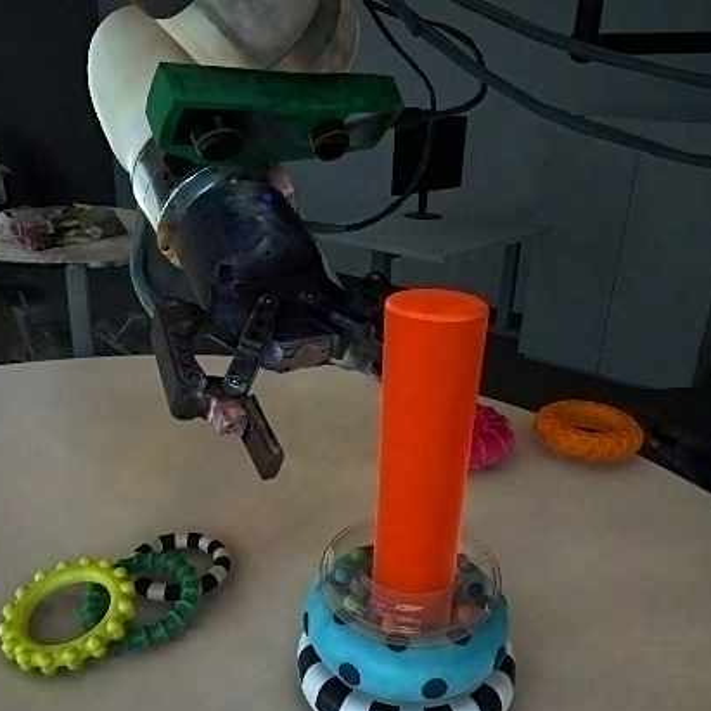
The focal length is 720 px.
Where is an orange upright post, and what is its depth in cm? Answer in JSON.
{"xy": [407, 488], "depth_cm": 29.3}
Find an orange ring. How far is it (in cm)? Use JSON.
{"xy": [554, 431], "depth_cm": 58.4}
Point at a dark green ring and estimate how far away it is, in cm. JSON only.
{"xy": [187, 602], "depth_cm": 38.0}
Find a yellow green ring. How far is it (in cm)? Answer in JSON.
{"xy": [120, 614], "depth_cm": 36.4}
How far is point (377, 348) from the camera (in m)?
0.395
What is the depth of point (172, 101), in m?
0.325
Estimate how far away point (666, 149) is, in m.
0.273
